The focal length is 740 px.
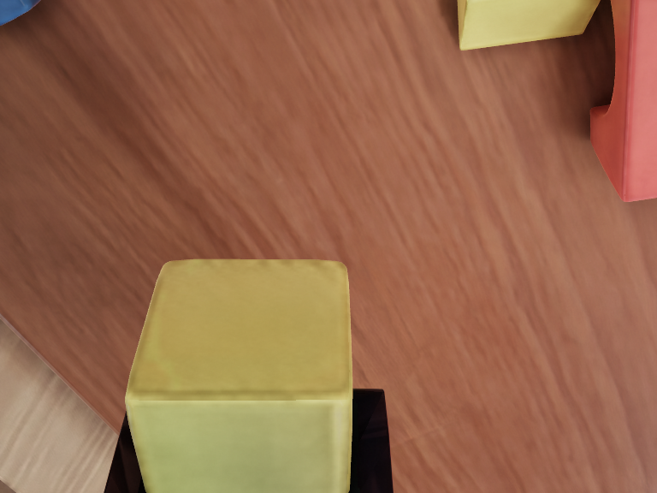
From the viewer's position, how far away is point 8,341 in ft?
0.85

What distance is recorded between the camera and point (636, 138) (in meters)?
0.16

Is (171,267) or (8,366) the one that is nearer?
(171,267)

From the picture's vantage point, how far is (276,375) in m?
0.10

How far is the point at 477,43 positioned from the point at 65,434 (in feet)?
0.66

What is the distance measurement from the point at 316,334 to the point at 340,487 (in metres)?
0.02

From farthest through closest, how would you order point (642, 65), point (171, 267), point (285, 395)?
point (642, 65), point (171, 267), point (285, 395)

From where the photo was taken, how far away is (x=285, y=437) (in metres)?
0.10

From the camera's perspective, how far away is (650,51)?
0.15 metres

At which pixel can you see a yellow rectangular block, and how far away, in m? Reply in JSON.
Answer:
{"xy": [267, 326], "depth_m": 0.102}

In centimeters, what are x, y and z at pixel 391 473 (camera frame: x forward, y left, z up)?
(10.7, -0.9, -3.3)

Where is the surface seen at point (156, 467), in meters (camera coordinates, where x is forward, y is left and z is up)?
(0.099, 0.023, -0.030)

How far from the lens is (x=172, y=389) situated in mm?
93

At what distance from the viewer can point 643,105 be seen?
0.16 metres

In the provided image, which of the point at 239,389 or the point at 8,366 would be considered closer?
the point at 239,389

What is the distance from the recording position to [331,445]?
97 mm

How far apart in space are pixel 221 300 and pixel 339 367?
21 mm
